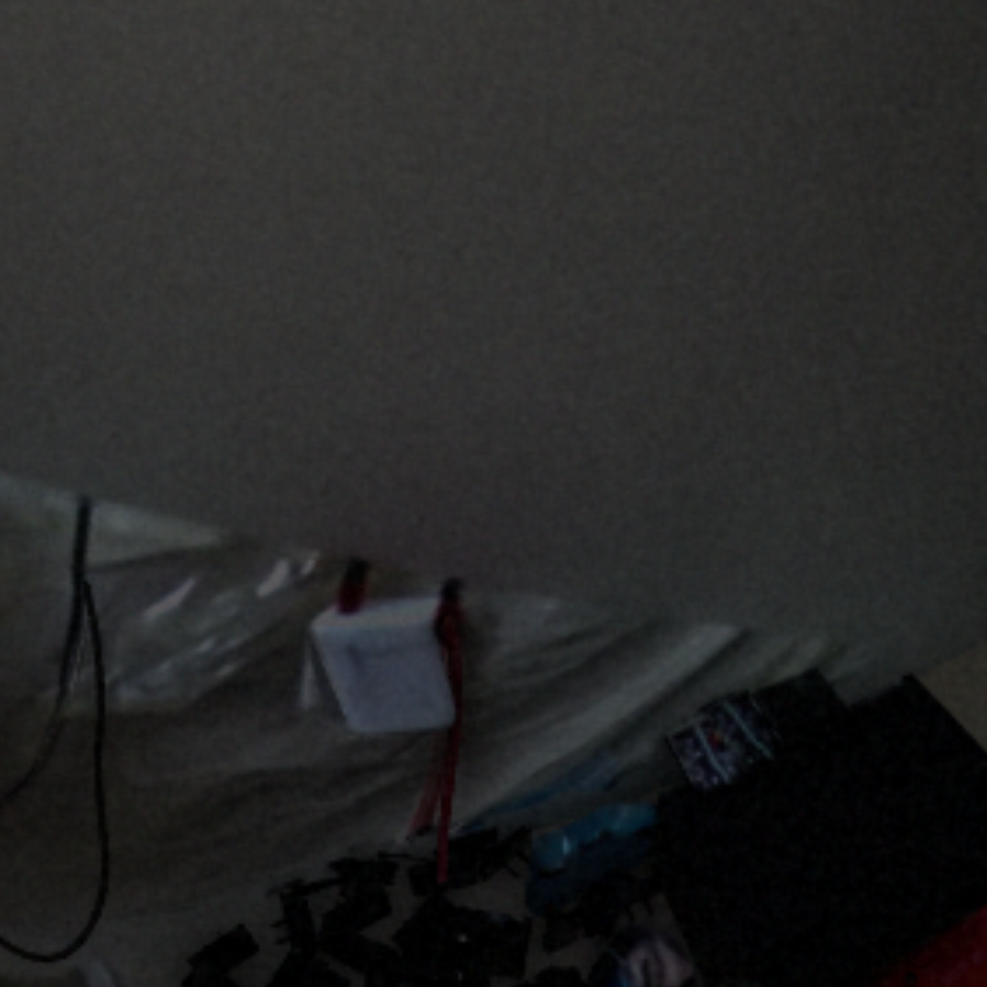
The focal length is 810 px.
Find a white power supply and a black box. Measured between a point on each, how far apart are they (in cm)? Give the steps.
White power supply: pixel (358, 698), depth ≈ 33.6 cm
Black box: pixel (782, 897), depth ≈ 36.4 cm
Offset in the image plane ≈ 26.6 cm
Depth offset = 36.4 - 33.6 = 2.8 cm
Distance = √(offset in the image plane² + depth offset²) = √(26.6² + 2.8²) = 26.7 cm
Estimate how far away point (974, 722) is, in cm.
51.8
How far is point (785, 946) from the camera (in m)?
0.349
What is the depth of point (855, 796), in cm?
40.9
